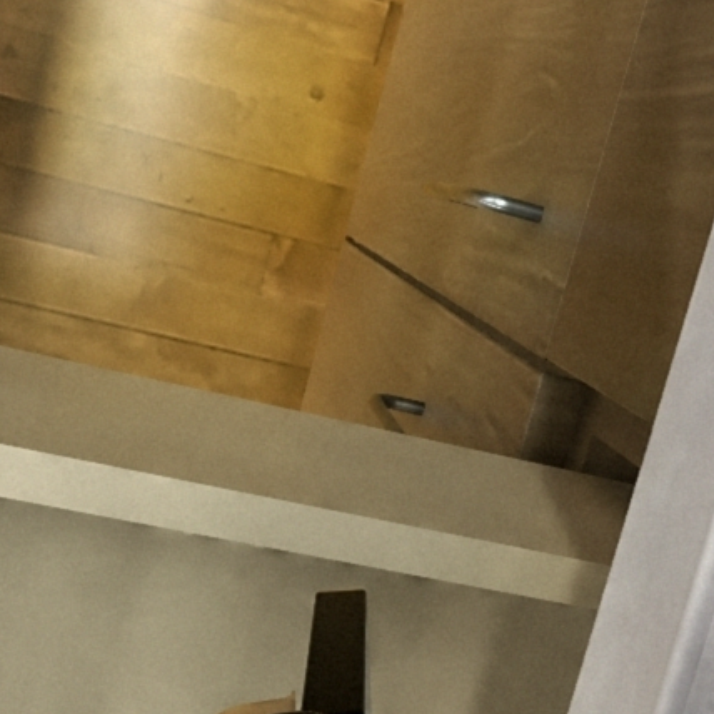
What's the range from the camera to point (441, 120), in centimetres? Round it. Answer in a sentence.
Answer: The camera is separated from point (441, 120) by 67 centimetres.
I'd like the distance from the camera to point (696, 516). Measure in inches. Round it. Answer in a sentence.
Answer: From the lens, point (696, 516) is about 8 inches away.
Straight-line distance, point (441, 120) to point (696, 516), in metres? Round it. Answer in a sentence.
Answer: The distance from point (441, 120) to point (696, 516) is 0.49 metres.
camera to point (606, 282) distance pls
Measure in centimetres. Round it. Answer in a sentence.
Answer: Point (606, 282) sits 36 centimetres from the camera.
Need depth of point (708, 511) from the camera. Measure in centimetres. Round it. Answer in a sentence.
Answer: Relative to the camera, point (708, 511) sits at a depth of 21 centimetres.
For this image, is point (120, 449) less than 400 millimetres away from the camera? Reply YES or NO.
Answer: YES
